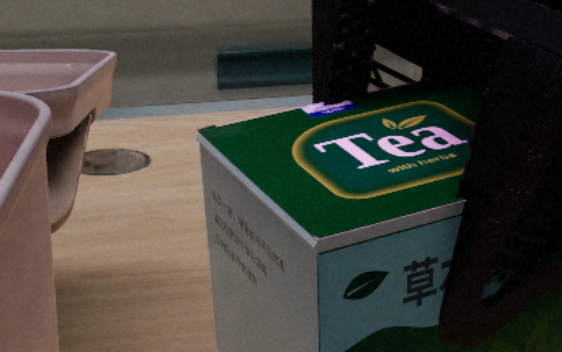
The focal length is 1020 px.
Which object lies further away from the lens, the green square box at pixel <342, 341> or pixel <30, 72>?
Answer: pixel <30, 72>
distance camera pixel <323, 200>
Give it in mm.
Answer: about 247 mm
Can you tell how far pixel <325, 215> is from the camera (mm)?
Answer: about 240 mm
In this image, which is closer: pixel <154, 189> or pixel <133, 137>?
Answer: pixel <154, 189>
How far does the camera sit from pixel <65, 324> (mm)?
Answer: about 414 mm
